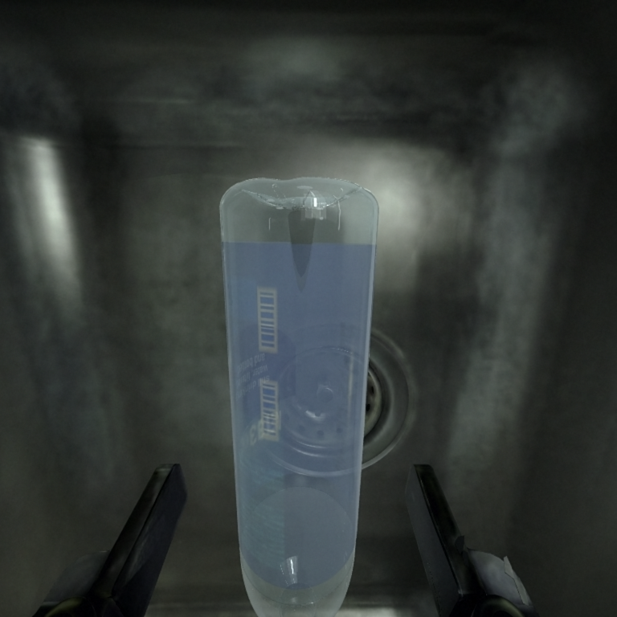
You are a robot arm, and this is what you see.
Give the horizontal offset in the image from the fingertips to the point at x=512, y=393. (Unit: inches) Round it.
Looks like 5 in to the right.
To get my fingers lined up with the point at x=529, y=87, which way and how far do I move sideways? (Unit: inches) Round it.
Maybe 4 in to the right.
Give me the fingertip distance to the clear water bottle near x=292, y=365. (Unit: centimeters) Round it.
Around 4 cm to the clear water bottle near x=292, y=365.
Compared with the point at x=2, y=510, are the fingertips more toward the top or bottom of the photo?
The fingertips are nearer the top of the photo than the point at x=2, y=510.
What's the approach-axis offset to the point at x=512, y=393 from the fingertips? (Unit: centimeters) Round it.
5 cm.
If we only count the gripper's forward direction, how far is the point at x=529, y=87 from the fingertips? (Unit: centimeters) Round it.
9 cm along the approach axis.
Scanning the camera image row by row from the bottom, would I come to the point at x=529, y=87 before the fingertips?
No.
